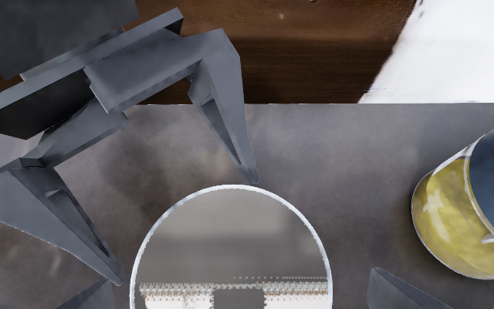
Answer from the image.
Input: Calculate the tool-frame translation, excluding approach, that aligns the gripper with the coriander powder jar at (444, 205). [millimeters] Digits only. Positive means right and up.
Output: (137, -24)
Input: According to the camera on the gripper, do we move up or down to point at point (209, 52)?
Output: up
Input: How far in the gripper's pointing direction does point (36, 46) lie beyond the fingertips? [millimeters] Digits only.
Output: 7
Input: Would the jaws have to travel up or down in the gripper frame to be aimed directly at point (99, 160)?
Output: down
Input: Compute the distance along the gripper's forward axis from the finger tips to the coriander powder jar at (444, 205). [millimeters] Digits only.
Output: 95
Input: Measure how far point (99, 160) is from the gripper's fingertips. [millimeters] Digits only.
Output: 201
